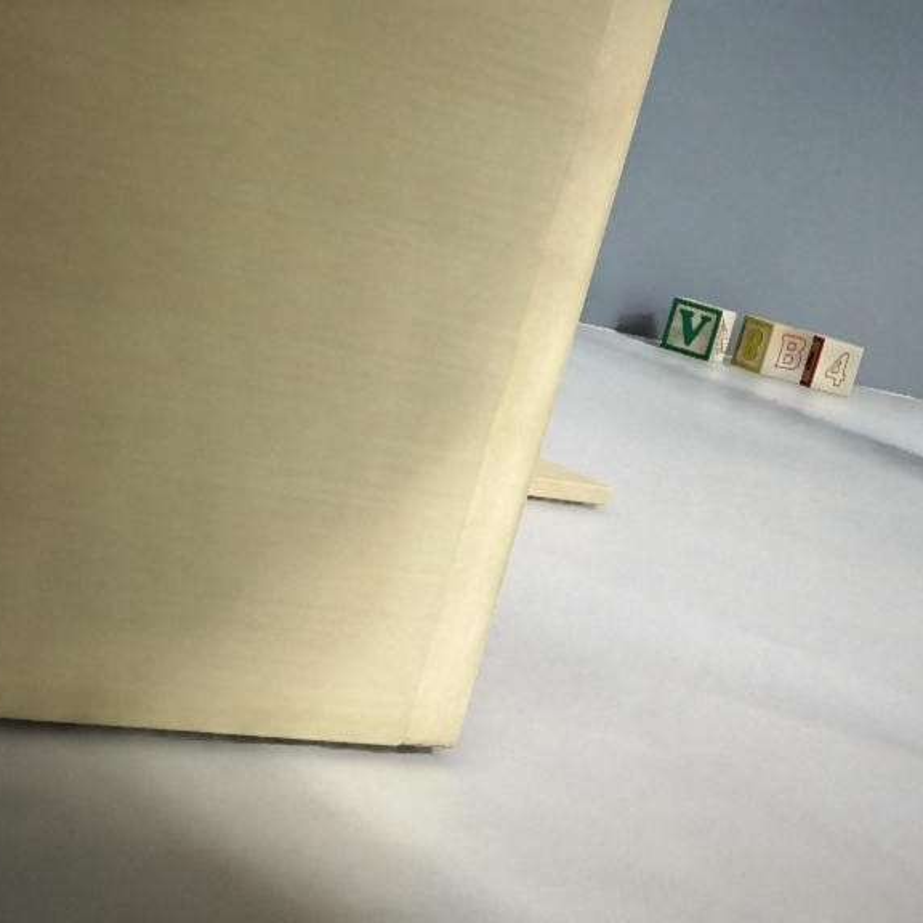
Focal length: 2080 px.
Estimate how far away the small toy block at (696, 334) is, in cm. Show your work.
Actual size ≈ 3.1 cm
Edges: (690, 355), (706, 302)
Size in pixels = sqrt((706 - 690)^2 + (355 - 302)^2) = 55 px
Depth = focal length * actual size / size in pixels = 2080 * 3.1 / 55 = 117.2 cm
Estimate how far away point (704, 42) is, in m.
1.186
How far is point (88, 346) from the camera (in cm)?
22.7
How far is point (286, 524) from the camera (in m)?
0.247
